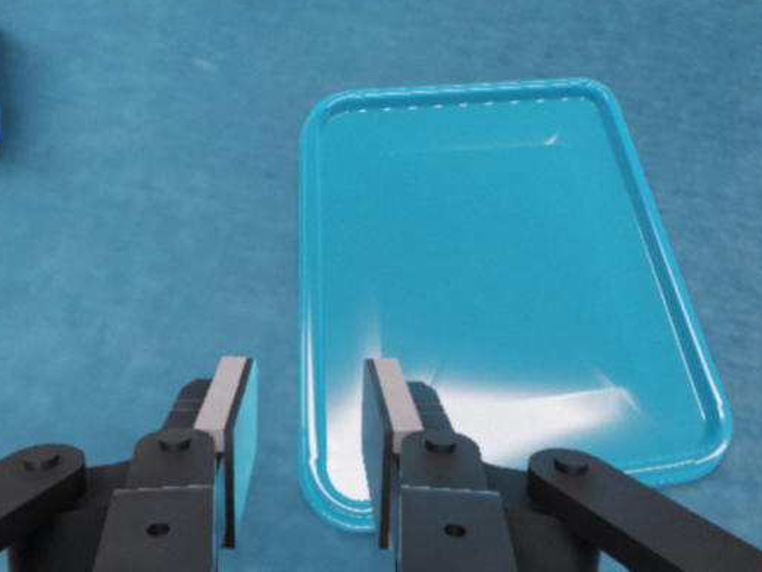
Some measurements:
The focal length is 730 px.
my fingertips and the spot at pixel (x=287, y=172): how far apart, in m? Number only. 0.108
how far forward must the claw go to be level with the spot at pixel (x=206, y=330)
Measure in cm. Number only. 6.4
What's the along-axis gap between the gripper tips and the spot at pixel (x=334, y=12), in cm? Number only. 14.8
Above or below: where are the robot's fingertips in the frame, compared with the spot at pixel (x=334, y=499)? Above
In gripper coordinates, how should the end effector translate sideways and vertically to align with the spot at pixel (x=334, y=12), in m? right by 0.009; up by 0.093
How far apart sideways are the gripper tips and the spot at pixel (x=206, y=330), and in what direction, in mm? left by 30
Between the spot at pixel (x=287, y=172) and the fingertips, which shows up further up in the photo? The spot at pixel (x=287, y=172)
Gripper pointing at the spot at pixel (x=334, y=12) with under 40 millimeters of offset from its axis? No
